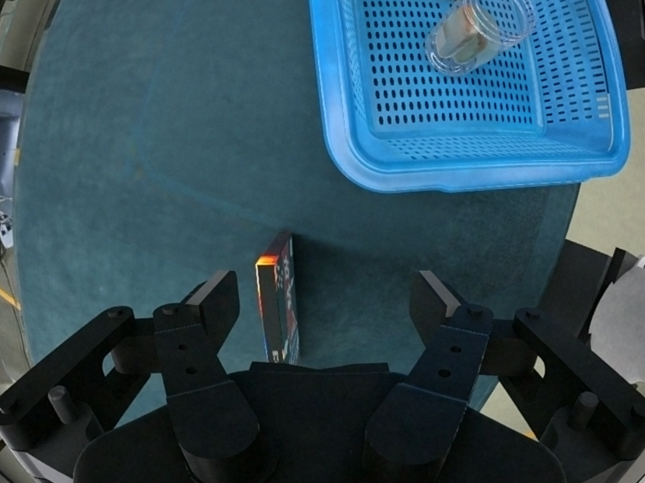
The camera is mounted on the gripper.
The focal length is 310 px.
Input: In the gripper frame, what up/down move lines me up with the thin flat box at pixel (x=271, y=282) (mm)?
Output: For the arm to point straight at the thin flat box at pixel (x=271, y=282), its up/down shift in the tool frame is 20 millimetres down.
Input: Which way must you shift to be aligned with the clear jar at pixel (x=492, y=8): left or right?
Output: It's right for the clear jar at pixel (x=492, y=8).
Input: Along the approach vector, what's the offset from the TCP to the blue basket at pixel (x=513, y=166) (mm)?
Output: The blue basket at pixel (x=513, y=166) is 55 millimetres ahead.
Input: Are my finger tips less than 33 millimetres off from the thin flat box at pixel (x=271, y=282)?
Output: nope
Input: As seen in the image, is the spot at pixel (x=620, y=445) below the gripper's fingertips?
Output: Yep.
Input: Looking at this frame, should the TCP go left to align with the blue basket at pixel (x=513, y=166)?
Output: nope
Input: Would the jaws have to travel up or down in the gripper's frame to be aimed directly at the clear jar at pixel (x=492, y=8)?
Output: For pointing at the clear jar at pixel (x=492, y=8), the required vertical shift in the tool frame is up.
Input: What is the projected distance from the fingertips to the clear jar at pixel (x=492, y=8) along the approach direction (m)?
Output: Something like 0.085 metres.
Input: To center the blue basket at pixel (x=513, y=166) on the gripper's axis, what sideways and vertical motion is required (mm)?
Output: The alignment correction needed for the blue basket at pixel (x=513, y=166) in the end effector's frame is 122 millimetres right and 57 millimetres up.
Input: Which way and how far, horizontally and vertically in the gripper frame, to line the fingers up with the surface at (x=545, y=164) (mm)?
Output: In the tool frame, pointing the fingers straight at the surface at (x=545, y=164) calls for a shift of 151 millimetres right and 61 millimetres up.
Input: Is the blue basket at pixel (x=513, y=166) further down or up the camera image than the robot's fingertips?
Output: In the camera image, the blue basket at pixel (x=513, y=166) appears further up.
